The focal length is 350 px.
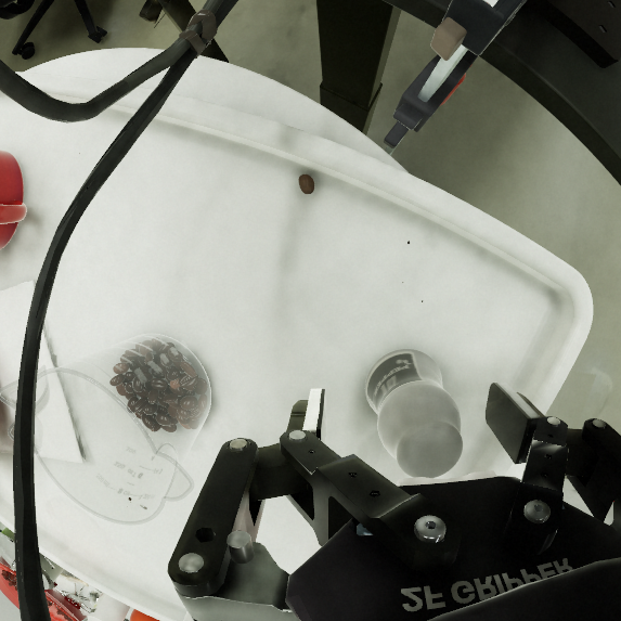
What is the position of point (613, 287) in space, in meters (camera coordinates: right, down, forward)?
(0.977, -0.082, 0.841)

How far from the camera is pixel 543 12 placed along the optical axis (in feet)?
0.305

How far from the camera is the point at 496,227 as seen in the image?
14.9cm

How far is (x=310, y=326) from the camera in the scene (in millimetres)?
190

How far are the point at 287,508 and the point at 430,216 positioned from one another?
207 millimetres

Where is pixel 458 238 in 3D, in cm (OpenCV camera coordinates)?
(7.7, -3.8, 17.1)

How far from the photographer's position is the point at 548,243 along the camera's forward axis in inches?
33.09

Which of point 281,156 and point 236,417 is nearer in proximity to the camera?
point 281,156

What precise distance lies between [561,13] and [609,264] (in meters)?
1.119

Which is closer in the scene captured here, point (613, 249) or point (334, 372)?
point (334, 372)

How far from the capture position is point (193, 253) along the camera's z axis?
0.187 metres

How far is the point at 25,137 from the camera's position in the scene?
0.585 feet

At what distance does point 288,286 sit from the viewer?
7.35 inches

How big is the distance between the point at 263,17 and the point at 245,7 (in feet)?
0.261

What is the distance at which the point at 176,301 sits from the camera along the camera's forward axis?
0.194 metres

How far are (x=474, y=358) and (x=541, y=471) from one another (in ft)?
0.392

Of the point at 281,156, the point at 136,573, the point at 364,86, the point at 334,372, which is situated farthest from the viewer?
the point at 364,86
